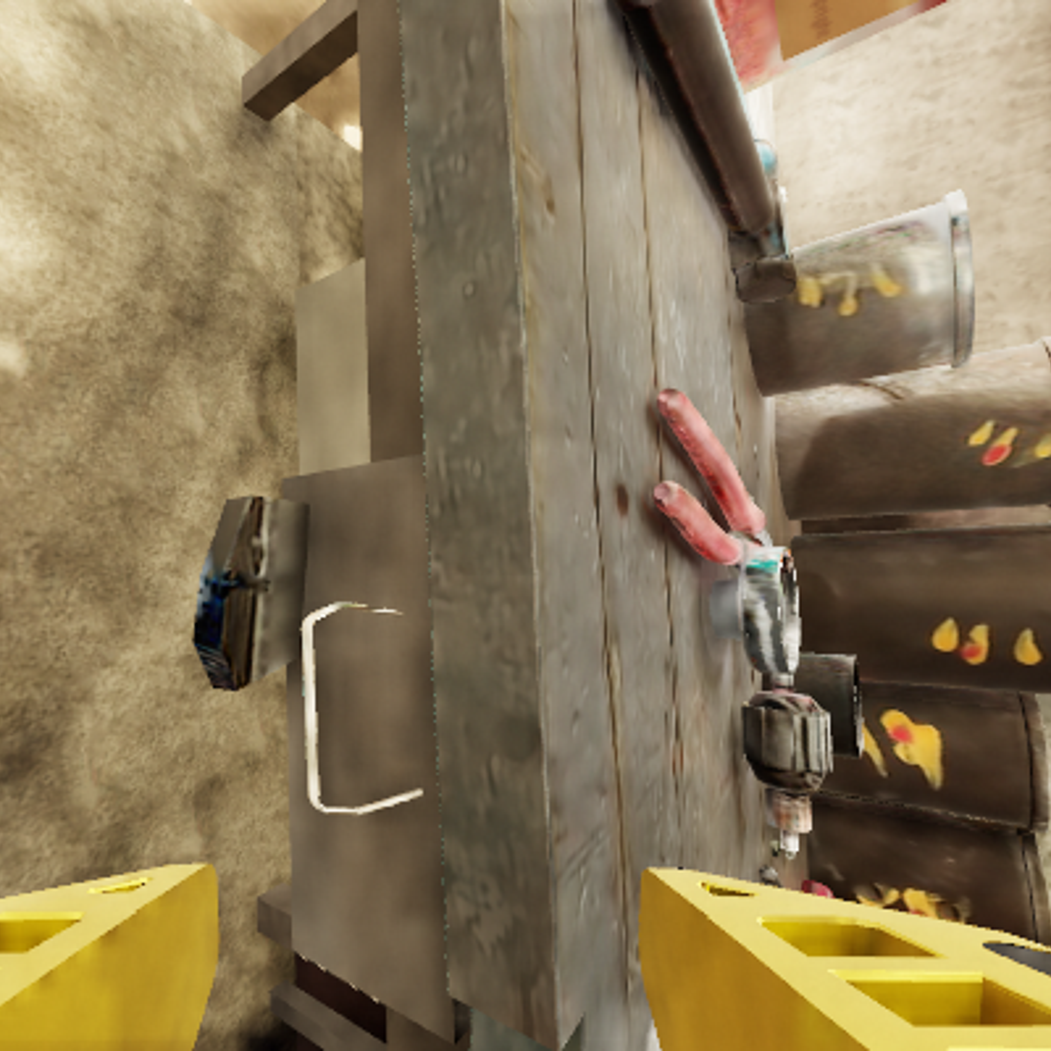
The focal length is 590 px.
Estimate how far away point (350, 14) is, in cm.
82.2
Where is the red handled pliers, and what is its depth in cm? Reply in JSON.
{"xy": [723, 487], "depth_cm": 27.5}
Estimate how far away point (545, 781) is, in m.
0.15
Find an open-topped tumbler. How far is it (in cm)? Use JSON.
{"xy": [926, 306], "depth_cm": 34.0}
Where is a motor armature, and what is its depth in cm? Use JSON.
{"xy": [779, 731], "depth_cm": 28.6}
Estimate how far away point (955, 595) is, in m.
0.40
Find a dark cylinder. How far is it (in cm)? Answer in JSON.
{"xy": [999, 584], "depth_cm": 39.2}
